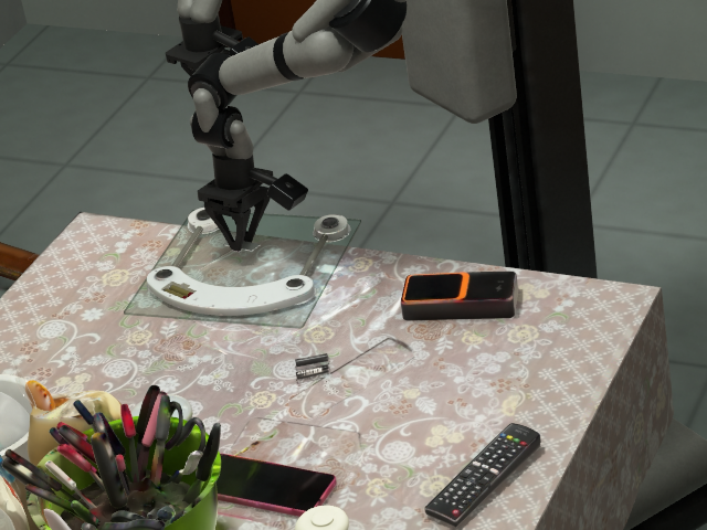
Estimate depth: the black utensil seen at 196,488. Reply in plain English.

The black utensil seen at 196,488 is at a depth of 8.0 feet.

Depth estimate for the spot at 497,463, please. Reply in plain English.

The picture puts the spot at 497,463 at a depth of 8.3 feet.

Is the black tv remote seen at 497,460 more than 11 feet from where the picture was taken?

no

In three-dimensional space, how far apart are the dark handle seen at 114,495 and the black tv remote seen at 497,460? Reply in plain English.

Taking depth into account, the dark handle seen at 114,495 and the black tv remote seen at 497,460 are 1.5 feet apart.

